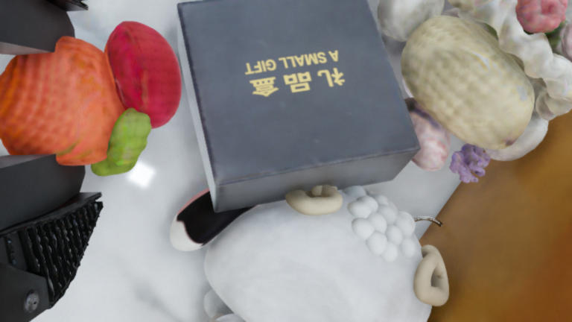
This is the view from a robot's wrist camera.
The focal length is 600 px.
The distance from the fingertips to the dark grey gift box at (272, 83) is 68 mm.
